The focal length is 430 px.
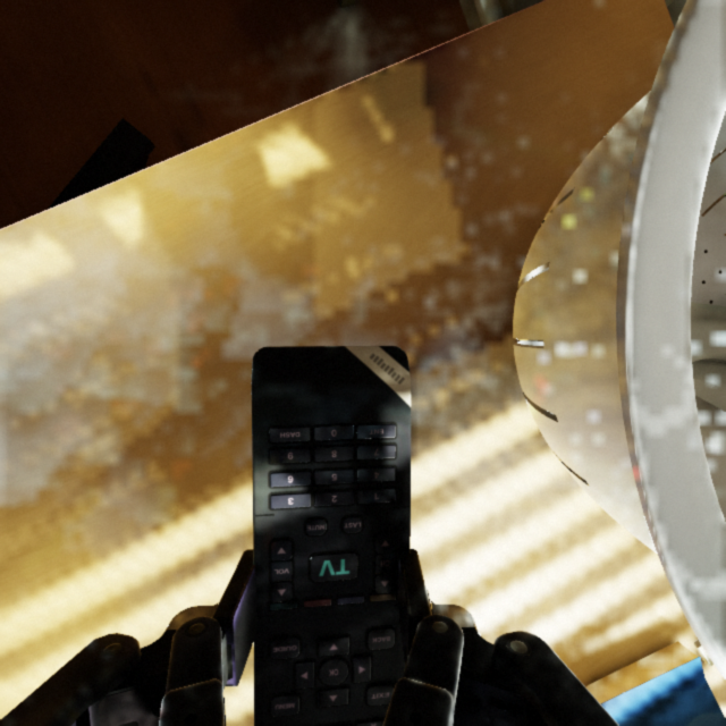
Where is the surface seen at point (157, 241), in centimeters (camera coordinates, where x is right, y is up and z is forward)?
(-10.3, 6.1, 21.4)

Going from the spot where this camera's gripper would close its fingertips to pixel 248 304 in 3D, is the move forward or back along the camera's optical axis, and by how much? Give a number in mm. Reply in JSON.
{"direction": "forward", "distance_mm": 64}

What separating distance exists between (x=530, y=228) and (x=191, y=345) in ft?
0.654

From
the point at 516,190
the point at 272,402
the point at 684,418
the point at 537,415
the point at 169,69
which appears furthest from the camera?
the point at 169,69

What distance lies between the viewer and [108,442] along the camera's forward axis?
0.704 feet

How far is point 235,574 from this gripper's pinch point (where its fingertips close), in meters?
0.037

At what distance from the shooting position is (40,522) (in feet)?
0.693

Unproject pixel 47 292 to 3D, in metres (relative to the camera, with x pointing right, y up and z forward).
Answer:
(-0.153, 0.034, 0.206)

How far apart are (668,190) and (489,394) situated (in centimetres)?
17.4

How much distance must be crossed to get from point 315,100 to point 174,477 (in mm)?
209

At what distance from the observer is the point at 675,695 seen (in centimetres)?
26.1

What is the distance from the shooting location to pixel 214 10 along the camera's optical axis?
0.896 metres

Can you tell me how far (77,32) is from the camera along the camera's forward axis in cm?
85.5

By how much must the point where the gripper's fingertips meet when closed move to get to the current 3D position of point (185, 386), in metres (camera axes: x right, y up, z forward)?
(-0.080, 0.064, 0.061)

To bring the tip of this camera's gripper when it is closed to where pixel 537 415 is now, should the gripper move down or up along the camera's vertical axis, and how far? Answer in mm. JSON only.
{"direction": "up", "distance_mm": 54}

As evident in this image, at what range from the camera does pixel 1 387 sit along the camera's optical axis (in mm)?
205

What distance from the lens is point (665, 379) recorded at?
8.5 cm

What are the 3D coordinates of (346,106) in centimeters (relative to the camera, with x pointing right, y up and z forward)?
(-0.9, 13.6, 22.6)

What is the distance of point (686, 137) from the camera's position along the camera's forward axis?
84 mm

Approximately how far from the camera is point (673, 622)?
0.913 ft

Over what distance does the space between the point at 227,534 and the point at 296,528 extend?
104mm

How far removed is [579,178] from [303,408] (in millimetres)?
128

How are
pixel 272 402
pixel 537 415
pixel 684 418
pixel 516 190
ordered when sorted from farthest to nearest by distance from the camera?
pixel 516 190, pixel 537 415, pixel 272 402, pixel 684 418

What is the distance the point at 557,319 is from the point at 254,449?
0.110m

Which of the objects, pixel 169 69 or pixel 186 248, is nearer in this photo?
pixel 186 248

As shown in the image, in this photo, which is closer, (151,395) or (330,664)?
(330,664)

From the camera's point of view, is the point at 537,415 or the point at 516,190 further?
the point at 516,190
